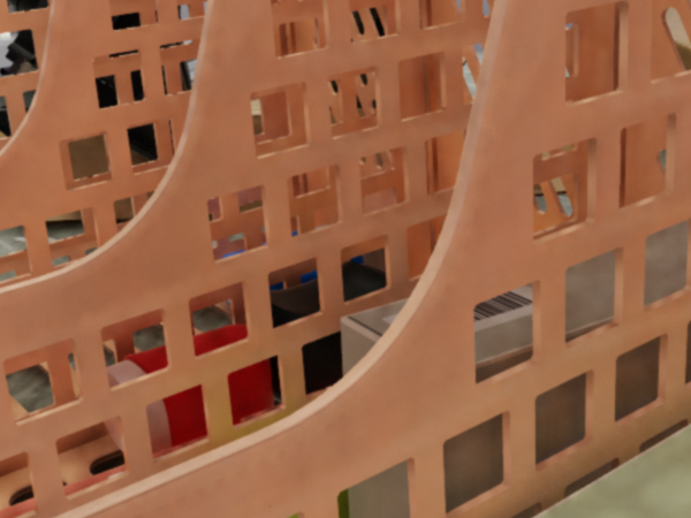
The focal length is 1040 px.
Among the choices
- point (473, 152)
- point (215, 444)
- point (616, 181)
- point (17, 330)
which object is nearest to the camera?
point (473, 152)

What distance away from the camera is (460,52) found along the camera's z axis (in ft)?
0.830

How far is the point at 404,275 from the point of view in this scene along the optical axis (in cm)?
26.0

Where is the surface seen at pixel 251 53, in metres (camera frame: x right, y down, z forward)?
(-0.020, -0.043, 0.217)

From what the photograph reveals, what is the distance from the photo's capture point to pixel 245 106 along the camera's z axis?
0.719 ft

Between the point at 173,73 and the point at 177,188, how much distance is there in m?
0.183

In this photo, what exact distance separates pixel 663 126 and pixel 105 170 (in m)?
0.305

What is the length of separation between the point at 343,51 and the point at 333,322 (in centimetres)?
6.5

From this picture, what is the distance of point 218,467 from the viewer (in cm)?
13.5

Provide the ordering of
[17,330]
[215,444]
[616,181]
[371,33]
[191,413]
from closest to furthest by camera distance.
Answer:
1. [616,181]
2. [17,330]
3. [215,444]
4. [191,413]
5. [371,33]

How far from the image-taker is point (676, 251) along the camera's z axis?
0.243 m

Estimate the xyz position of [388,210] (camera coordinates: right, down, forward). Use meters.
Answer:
(0.010, -0.012, 0.251)

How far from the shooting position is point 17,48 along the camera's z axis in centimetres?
44.8

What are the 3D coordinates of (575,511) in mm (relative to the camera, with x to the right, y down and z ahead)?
(37, 40, 169)

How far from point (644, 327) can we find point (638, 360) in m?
0.030

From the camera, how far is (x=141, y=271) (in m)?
0.214

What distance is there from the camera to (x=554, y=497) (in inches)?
7.22

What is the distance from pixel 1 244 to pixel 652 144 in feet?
1.090

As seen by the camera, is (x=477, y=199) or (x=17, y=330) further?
(x=17, y=330)

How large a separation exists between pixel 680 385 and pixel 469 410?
0.057m

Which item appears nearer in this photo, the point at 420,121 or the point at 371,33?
the point at 420,121

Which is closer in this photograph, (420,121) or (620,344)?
(620,344)

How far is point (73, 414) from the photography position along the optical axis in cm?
21.2
